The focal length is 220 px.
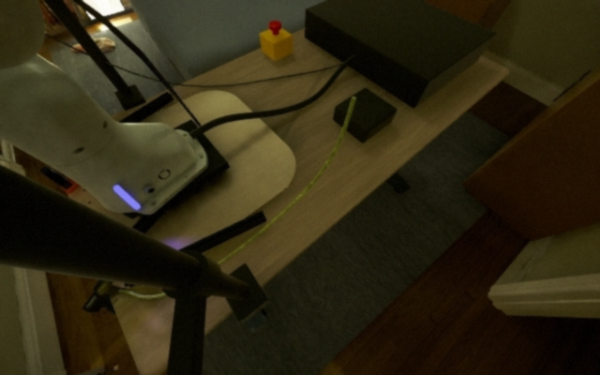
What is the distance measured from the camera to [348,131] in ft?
1.933

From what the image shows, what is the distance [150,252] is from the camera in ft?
0.434

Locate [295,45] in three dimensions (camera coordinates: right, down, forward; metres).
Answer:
(-0.015, -0.503, 0.792)

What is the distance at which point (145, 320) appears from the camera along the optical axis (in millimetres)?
390

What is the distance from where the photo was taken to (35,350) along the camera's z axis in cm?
92.6

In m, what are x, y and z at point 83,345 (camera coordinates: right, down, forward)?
(-0.991, 0.725, 1.027)

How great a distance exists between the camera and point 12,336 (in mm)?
896

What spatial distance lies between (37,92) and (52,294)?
1.426 m

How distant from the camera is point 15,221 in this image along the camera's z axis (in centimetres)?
7.0

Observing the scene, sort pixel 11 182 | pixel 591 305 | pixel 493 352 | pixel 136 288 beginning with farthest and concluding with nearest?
pixel 493 352, pixel 591 305, pixel 136 288, pixel 11 182

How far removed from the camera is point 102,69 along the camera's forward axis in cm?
56.2

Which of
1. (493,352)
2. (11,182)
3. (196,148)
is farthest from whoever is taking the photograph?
(493,352)

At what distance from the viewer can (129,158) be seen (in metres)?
0.377

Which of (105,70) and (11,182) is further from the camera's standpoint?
(105,70)

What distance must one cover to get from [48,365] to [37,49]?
139.8cm

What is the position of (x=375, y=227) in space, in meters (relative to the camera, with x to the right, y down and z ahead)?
(0.438, 0.231, 1.298)

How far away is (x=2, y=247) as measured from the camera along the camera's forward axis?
0.070 meters

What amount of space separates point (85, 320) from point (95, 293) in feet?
3.492

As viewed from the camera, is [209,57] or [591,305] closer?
[591,305]

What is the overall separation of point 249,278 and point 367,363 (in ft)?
3.094

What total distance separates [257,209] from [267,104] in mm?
332

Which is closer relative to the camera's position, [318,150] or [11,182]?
[11,182]

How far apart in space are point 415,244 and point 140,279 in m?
1.369
